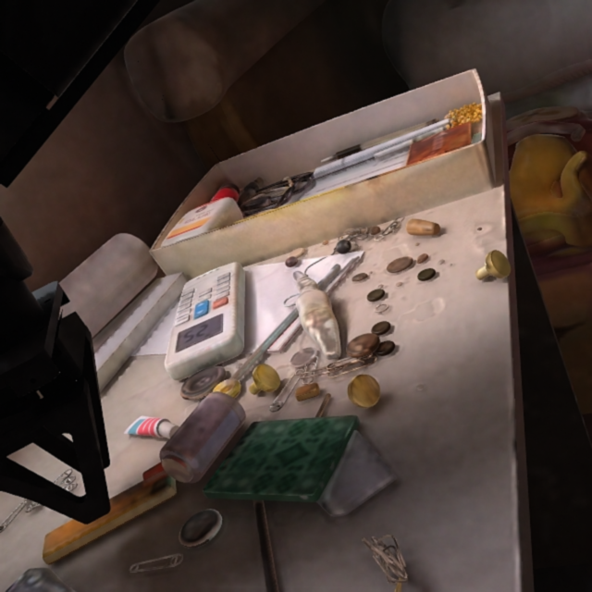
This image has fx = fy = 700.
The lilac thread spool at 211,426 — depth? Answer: 379 millimeters
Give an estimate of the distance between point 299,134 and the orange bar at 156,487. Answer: 492 millimeters
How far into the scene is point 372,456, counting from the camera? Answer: 329 millimeters
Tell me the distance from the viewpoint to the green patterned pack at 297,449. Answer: 351 millimeters
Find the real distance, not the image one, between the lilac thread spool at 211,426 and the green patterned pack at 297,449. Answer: 54 millimeters
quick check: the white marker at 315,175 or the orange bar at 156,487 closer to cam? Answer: the orange bar
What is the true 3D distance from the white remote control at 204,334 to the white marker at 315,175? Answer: 308 millimeters
